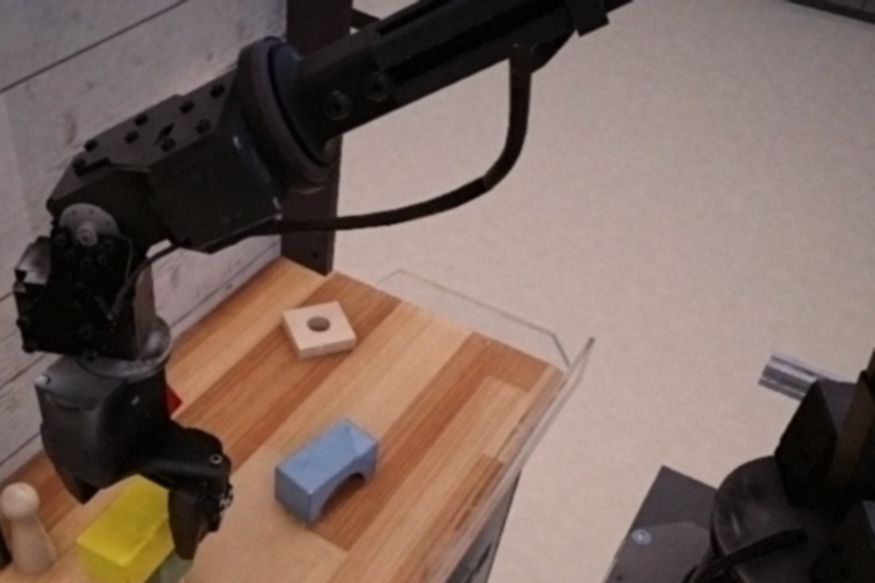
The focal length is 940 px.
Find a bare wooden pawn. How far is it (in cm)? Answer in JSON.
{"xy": [36, 551], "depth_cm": 51.2}
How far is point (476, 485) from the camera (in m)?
0.585
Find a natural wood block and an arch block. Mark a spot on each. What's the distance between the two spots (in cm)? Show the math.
Natural wood block: at (316, 316), depth ~ 67.6 cm
Arch block: at (320, 469), depth ~ 54.6 cm
Offset across the image ~ 10.3 cm
Depth offset = 67.6 - 54.6 = 13.0 cm
Distance = sqrt(offset across the image**2 + depth offset**2) = sqrt(10.3**2 + 13.0**2) = 16.6 cm
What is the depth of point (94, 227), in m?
0.314
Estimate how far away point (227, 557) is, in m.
0.537
